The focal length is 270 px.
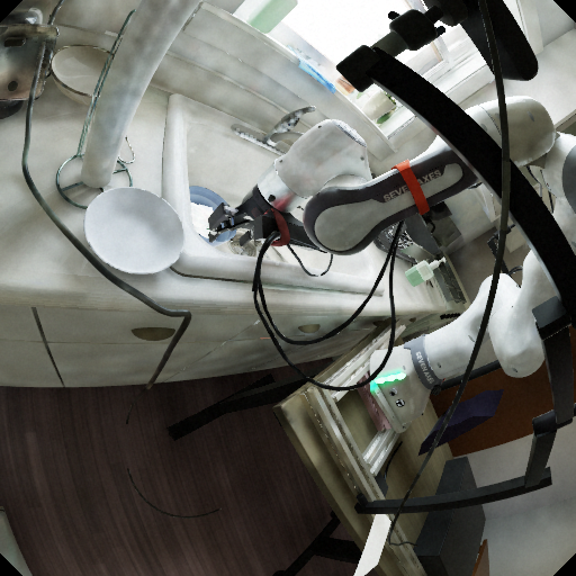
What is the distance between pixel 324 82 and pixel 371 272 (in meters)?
0.583

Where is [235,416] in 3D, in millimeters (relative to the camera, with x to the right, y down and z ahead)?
(-259, 638, 1216)

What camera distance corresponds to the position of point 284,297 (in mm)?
465

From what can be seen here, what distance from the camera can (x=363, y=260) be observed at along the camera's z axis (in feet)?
2.547

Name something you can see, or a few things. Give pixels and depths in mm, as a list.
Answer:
- small white bowl (141,223): 328 mm
- faucet (279,126): 656 mm
- paper towel holder (120,93): 201 mm

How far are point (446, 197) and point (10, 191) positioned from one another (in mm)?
560

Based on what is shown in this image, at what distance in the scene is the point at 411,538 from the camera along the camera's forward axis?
1.503 ft

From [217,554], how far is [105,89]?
1.518m

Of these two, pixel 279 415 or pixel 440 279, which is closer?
pixel 279 415

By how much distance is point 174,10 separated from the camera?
0.143m

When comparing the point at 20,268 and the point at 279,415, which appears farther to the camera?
the point at 279,415

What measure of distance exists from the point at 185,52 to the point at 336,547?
1.990m

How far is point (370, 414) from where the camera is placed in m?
0.591

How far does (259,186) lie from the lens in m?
0.430

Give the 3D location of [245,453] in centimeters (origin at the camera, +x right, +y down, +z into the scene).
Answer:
(-20.7, 81.4, 114.1)

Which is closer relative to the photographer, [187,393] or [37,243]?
[37,243]

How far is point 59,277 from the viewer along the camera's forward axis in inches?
8.85

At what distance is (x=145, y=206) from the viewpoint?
329mm
